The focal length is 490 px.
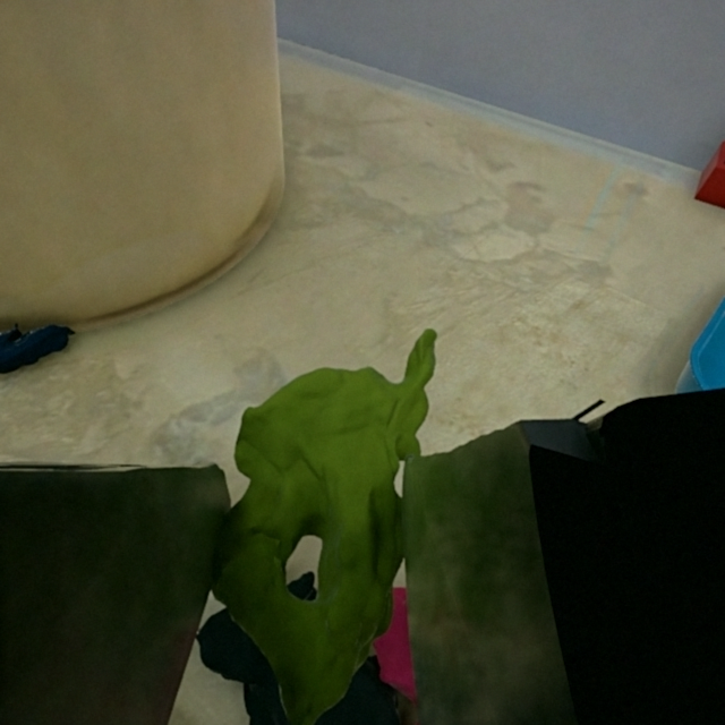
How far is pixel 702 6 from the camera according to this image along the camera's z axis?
257 mm

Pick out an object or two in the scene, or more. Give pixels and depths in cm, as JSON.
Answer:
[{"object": "green scrap", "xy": [307, 459], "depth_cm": 8.4}, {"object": "dark blue scrap", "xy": [27, 351], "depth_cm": 18.5}]

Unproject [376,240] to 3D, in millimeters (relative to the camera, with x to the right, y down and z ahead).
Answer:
(7, -61, 244)

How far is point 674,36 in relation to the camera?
0.27 m

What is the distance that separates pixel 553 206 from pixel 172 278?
7.90 inches

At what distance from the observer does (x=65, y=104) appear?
0.14m

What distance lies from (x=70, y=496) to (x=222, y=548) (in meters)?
0.04

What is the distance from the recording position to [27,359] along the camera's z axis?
0.615 feet

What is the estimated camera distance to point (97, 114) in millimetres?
143

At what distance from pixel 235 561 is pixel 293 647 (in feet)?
0.05

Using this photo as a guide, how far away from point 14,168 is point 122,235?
3.8 cm

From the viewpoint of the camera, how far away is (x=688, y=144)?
301 millimetres

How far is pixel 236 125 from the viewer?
0.609ft

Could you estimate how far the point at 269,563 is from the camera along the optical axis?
0.248ft

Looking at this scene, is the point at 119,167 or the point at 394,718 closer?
the point at 394,718

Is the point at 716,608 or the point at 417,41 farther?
the point at 417,41

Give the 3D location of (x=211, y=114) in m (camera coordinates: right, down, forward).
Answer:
(-0.053, -0.087, 0.172)
